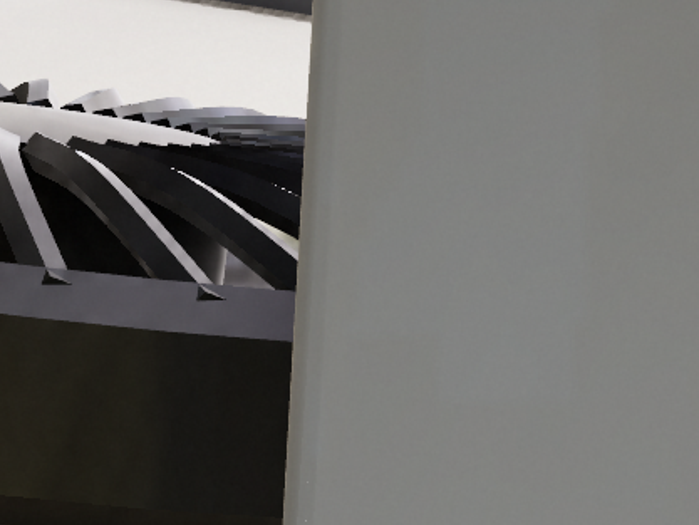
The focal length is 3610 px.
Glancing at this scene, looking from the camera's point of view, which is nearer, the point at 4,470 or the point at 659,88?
the point at 659,88

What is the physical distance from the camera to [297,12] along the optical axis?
1104 mm

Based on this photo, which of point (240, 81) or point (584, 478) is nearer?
point (584, 478)

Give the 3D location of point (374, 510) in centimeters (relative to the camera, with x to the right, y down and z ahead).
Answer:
(0.2, 2.2, 32.5)

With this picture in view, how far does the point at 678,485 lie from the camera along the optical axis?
0.309 meters

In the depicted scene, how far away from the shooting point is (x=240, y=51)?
1047mm

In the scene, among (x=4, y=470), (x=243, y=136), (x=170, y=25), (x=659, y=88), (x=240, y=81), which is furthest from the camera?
(x=170, y=25)

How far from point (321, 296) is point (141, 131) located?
0.173 metres

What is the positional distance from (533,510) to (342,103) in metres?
0.040

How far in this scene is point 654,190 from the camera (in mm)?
305

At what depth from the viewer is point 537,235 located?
31.2cm

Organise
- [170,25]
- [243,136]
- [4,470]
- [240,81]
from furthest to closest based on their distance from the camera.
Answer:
[170,25] → [240,81] → [243,136] → [4,470]

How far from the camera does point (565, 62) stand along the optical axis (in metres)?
0.307

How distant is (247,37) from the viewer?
1.069 meters

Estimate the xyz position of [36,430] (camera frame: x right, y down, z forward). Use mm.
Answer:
(-34, 18, 396)

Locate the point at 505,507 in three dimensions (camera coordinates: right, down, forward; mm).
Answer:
(14, 22, 318)

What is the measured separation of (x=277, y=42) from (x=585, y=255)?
759mm

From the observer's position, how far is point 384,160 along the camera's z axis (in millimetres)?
318

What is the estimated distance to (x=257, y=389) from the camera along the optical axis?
0.402 metres

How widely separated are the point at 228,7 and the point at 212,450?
2.381ft

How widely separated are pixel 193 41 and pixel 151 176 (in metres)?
0.621

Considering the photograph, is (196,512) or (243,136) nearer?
(196,512)

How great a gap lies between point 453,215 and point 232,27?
30.44 inches
